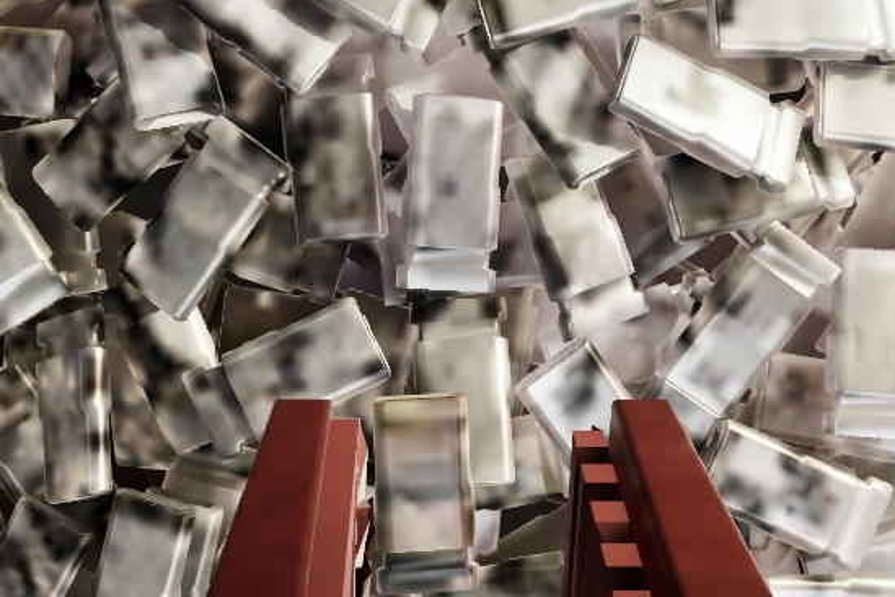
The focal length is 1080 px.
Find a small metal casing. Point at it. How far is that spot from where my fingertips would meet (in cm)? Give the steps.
Where the fingertips would meet: at (469, 537), depth ≈ 7.8 cm
Small metal casing: at (408, 511), depth ≈ 9.2 cm
Forward = object depth - fingertip depth = 9.2 - 7.8 = 1.4 cm
Right of the fingertips ≈ -0.5 cm
Down from the fingertips ≈ 0.1 cm
Straight-line distance = √(forward² + right² + down²) = √(1.4² + (-0.5)² + 0.1²) = 1.5 cm
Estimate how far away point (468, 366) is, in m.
0.097
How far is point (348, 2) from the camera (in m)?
0.092
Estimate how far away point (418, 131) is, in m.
0.094
